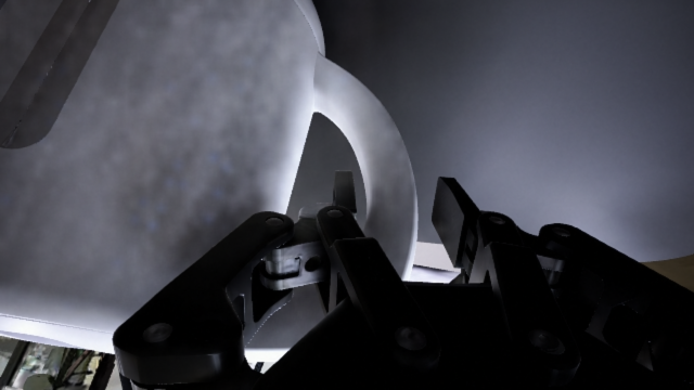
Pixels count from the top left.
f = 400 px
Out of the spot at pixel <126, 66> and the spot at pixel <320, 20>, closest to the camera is the spot at pixel <126, 66>.
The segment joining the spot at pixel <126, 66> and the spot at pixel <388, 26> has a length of 124 mm.
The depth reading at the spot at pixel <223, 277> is 93 mm.
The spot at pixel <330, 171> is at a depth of 333 mm.
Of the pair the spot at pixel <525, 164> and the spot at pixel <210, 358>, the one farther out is the spot at pixel <525, 164>.
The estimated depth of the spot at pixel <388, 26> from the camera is 197 mm.
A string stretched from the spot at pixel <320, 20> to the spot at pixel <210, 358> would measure 172 mm.
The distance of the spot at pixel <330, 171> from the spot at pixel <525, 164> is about 148 mm.
